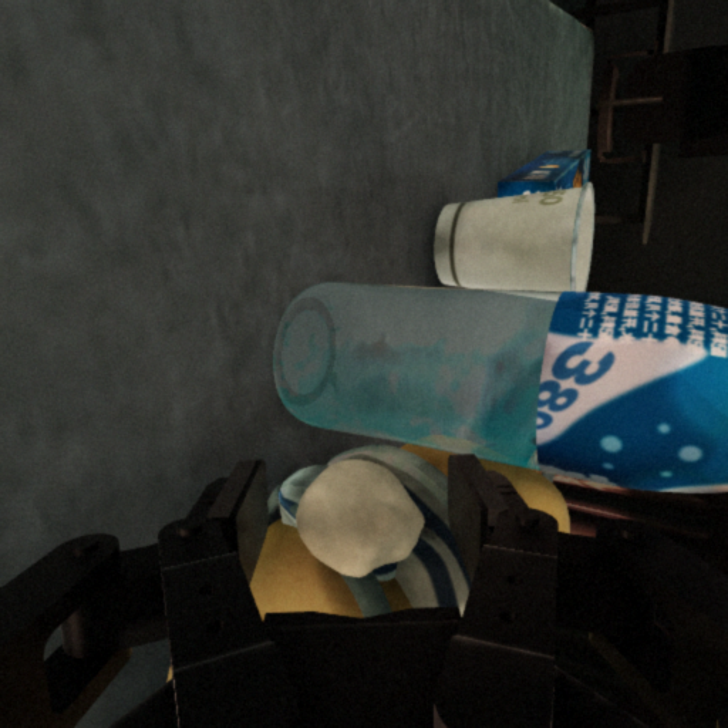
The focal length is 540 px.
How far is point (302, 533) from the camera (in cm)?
13.8
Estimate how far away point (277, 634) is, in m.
0.080
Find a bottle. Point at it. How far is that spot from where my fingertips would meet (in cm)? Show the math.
Where the fingertips would meet: at (357, 493), depth ≈ 15.3 cm
Bottle: at (576, 404), depth ≈ 15.2 cm
Forward = object depth - fingertip depth = 15.2 - 15.3 = -0.1 cm
Right of the fingertips ≈ 6.1 cm
Down from the fingertips ≈ -2.5 cm
Straight-line distance = √(forward² + right² + down²) = √((-0.1)² + 6.1² + (-2.5)²) = 6.6 cm
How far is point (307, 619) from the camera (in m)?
0.085
